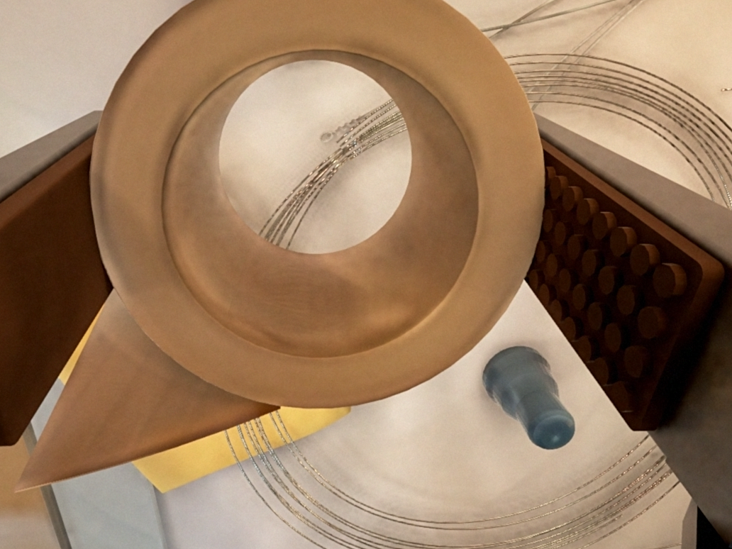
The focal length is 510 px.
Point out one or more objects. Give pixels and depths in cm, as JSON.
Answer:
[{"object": "silver wire coil", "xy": [563, 539], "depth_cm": 24.3}, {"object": "brown tape roll", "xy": [450, 240], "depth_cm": 8.4}, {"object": "thin wire", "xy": [604, 1], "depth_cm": 15.8}, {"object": "small blue stepped cylinder", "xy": [523, 362], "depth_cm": 19.8}]

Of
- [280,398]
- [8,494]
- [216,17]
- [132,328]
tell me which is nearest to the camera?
[216,17]

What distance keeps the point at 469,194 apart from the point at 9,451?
0.686ft

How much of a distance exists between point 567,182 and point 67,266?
64mm

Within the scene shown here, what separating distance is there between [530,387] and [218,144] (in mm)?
139

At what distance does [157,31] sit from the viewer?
6.0cm

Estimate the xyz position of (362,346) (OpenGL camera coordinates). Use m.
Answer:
(-0.001, -0.011, -0.081)

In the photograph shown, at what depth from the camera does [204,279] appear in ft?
0.263

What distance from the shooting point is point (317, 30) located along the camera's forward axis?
2.44 inches

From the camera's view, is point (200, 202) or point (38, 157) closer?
point (38, 157)

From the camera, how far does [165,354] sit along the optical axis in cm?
10.1

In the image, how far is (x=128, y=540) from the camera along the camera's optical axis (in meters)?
0.219

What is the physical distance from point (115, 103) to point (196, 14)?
1.5 centimetres

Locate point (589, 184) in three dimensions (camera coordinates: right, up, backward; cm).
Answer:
(2.7, 1.1, -6.3)

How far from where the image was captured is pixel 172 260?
0.232 feet

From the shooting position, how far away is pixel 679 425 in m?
0.052

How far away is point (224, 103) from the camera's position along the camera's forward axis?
89mm

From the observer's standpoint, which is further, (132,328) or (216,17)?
(132,328)
